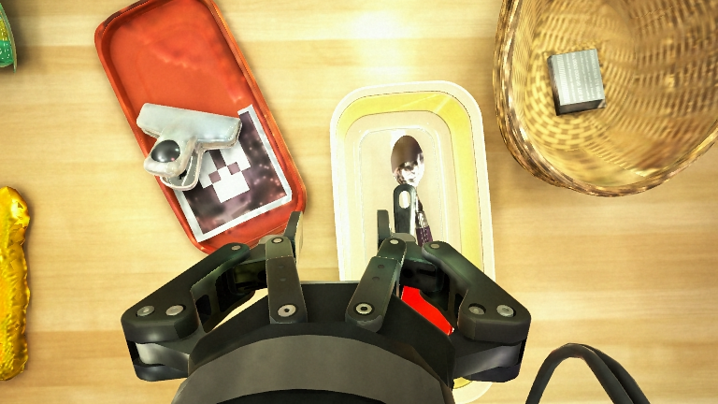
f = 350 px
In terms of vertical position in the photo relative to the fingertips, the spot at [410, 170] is further up.
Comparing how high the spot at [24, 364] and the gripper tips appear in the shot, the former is lower.
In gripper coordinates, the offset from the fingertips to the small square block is 0.186 m right, 0.072 m up and 0.115 m forward.
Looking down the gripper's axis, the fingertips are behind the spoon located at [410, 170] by 0.115 m.
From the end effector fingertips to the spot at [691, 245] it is 0.343 m.
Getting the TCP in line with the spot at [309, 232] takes 0.035 m left and 0.056 m down.
